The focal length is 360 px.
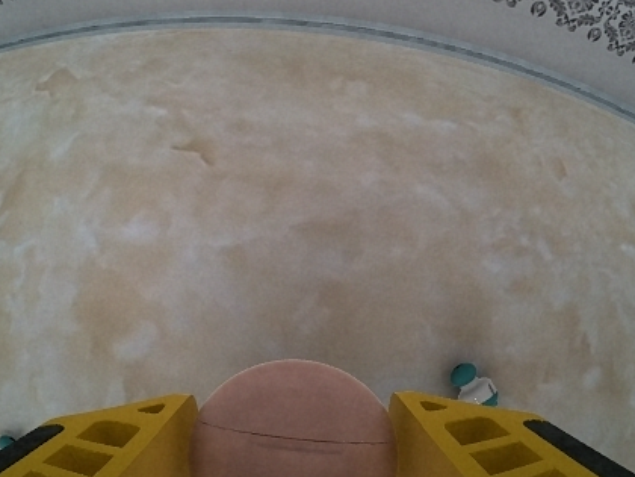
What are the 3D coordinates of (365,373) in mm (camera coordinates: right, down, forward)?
(21, 58, 147)

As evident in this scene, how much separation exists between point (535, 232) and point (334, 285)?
0.12 m

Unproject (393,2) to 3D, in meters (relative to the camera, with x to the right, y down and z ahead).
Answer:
(0.061, -0.181, 0.229)

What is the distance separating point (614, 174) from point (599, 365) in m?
0.14

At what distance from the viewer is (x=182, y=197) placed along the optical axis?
0.566 ft

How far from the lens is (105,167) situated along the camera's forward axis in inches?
6.98

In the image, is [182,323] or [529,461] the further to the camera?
[182,323]

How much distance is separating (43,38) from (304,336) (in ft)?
1.22

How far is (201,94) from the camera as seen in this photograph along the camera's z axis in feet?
0.65

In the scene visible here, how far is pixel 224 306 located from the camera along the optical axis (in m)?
0.15

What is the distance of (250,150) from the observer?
0.605 feet

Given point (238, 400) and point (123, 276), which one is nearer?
point (238, 400)

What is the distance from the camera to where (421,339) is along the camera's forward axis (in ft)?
0.50

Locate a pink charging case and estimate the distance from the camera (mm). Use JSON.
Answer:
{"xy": [346, 459], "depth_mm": 66}

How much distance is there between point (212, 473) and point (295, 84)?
20.3 cm

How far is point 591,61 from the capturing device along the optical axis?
22.5cm

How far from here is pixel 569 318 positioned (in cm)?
15.9

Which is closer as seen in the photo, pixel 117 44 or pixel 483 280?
pixel 483 280
